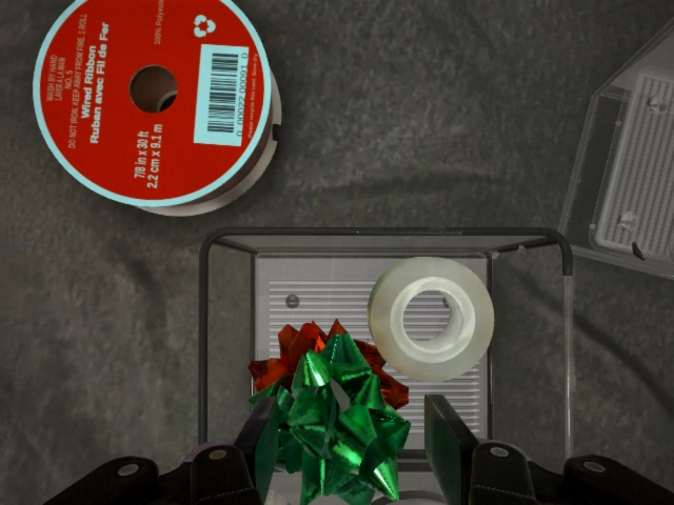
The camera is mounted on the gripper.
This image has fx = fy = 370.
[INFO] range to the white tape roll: 15.7cm.
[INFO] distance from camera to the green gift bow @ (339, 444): 12.7cm.
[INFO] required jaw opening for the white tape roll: 5.4cm.
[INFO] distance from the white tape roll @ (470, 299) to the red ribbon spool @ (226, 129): 12.6cm.
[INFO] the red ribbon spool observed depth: 15.4cm.
